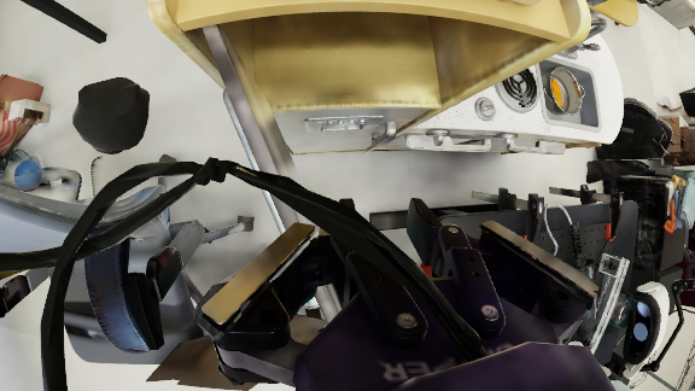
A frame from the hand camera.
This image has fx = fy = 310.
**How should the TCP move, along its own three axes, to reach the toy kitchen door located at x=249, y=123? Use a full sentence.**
In the end effector's own frame, reaching the toy kitchen door located at x=249, y=123 takes a move of 73 mm to the left, 48 mm up and 11 mm forward.

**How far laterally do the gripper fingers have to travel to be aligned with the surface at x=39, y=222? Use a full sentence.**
The lateral offset of the surface at x=39, y=222 from the gripper fingertips is 421 mm to the left.

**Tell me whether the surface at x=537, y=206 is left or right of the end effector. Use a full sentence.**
From the hand's current position, the surface at x=537, y=206 is to the right.

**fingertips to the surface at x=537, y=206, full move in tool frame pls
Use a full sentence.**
The hand-frame displacement from the fingertips to the surface at x=537, y=206 is 323 mm to the right, 87 mm down and 220 mm forward.

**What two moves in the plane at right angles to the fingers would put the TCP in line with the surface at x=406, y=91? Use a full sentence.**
Lining the jaws up with the surface at x=406, y=91 requires a translation of 88 mm to the right and 59 mm up.

